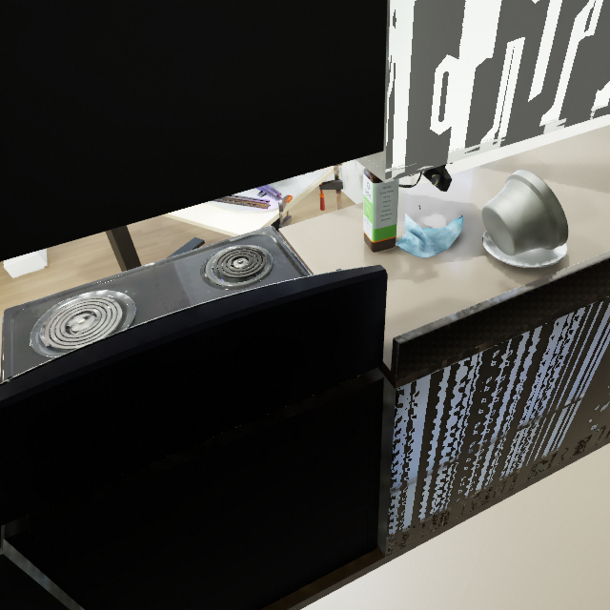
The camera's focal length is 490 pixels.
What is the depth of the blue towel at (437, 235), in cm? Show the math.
Actual size ≈ 15.0 cm
Edge pixels: (402, 235), (458, 236)
Size in pixels = √((458 - 402)² + (236 - 235)²) = 56 px
Distance = focal length · actual size / size in pixels = 490 · 15.0 / 56 = 131.2 cm
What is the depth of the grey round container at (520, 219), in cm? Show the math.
Actual size ≈ 19.6 cm
Edge pixels: (488, 233), (557, 198)
Size in pixels = √((557 - 488)² + (233 - 198)²) = 77 px
Distance = focal length · actual size / size in pixels = 490 · 19.6 / 77 = 124.7 cm
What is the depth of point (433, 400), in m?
1.132
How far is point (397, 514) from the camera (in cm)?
144.5
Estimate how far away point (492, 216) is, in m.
1.208
